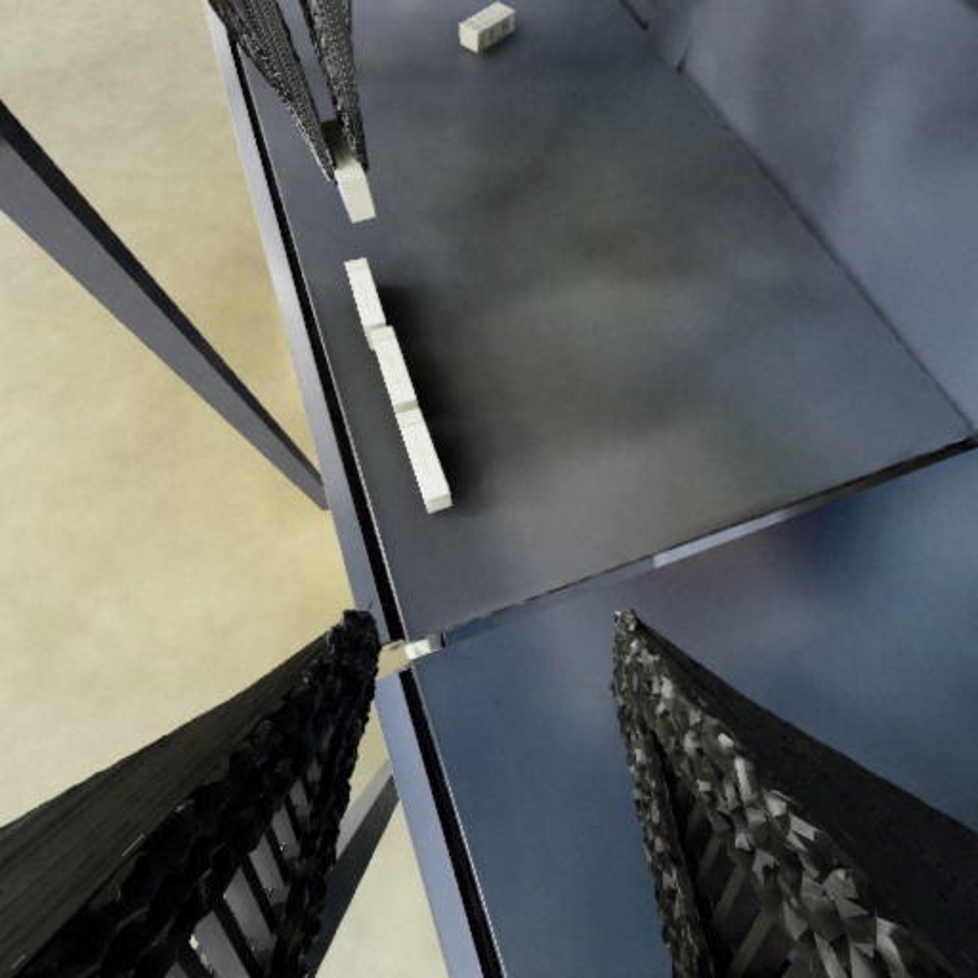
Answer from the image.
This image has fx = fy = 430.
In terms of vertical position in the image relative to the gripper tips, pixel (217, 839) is further down.
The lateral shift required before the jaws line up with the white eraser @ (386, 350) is 5 cm left.
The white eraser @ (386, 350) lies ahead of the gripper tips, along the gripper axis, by 13 cm.
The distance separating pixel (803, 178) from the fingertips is 33 cm.
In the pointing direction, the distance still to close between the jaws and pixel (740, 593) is 7 cm.
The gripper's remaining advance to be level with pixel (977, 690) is 5 cm.
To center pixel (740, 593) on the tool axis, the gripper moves 10 cm right and 5 cm down.
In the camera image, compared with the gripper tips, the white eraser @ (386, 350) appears higher.
